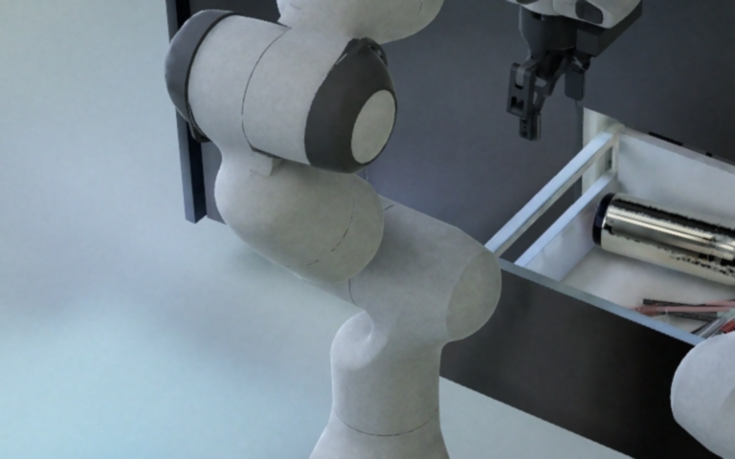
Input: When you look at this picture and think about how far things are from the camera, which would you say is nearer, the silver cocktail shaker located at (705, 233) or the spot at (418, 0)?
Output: The spot at (418, 0).
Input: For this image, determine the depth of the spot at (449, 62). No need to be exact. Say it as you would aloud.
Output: Three hundred twenty-two centimetres.
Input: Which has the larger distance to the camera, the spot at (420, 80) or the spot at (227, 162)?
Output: The spot at (420, 80).
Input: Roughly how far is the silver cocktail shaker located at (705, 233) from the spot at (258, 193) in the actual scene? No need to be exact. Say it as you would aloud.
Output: Eighty-seven centimetres.
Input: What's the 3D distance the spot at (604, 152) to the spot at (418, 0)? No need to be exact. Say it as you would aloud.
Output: Eighty centimetres.
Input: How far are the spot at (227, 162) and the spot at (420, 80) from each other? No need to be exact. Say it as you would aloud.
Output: Ninety-two centimetres.
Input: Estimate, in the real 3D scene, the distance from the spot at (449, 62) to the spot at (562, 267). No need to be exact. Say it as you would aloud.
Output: Thirty centimetres.
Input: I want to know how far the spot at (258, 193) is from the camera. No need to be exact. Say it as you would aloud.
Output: Two hundred thirty-four centimetres.
